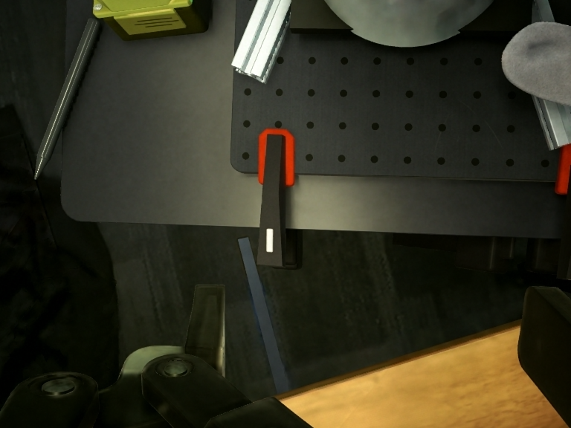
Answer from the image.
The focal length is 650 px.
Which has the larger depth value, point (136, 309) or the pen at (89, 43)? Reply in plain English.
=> Comparing the pen at (89, 43) and point (136, 309), the more distant object is point (136, 309).
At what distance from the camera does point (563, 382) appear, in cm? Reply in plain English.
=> The z-distance from the camera to point (563, 382) is 14.3 cm.
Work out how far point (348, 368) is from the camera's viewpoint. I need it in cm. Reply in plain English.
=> The range from the camera to point (348, 368) is 133.6 cm.
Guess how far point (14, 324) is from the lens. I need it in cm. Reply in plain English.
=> Point (14, 324) sits 133.5 cm from the camera.
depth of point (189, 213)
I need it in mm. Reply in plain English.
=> In this image, the depth of point (189, 213) is roughly 536 mm.
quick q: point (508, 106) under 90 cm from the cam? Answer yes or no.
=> yes
